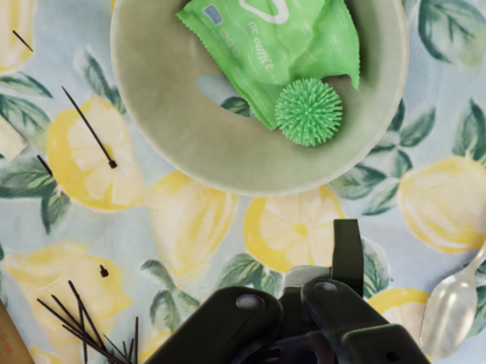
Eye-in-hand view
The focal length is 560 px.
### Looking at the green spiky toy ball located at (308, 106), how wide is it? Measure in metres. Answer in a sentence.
From the image, the width of the green spiky toy ball located at (308, 106) is estimated at 0.038 m.

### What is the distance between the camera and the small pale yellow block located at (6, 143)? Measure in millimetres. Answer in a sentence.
Relative to the camera, the small pale yellow block located at (6, 143) sits at a depth of 355 mm.

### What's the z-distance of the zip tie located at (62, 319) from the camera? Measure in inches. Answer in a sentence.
From the lens, the zip tie located at (62, 319) is about 15.7 in away.

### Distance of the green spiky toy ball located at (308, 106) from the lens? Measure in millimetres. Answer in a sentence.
The distance between the lens and the green spiky toy ball located at (308, 106) is 307 mm.

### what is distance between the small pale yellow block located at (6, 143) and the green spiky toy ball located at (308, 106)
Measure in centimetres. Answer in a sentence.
The small pale yellow block located at (6, 143) and the green spiky toy ball located at (308, 106) sit about 19.7 cm from each other.

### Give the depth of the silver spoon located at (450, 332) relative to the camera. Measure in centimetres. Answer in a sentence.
In camera coordinates, the silver spoon located at (450, 332) has a depth of 40.0 cm.

